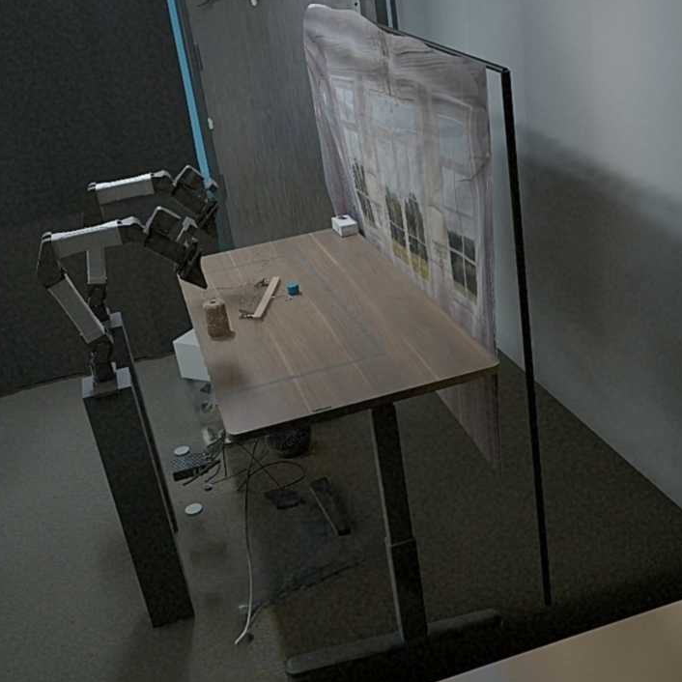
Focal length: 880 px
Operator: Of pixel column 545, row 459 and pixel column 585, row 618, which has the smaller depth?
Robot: Pixel column 585, row 618
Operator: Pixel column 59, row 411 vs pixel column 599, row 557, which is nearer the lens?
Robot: Pixel column 599, row 557
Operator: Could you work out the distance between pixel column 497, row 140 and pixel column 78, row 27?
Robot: About 6.6 ft
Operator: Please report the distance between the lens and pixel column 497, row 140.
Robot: About 12.3 ft
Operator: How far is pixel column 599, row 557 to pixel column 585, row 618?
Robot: About 0.9 ft
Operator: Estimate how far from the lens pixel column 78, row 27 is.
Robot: About 13.5 ft
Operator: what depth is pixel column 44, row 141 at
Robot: About 14.0 ft
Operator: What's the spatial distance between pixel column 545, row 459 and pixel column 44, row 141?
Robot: About 9.2 ft
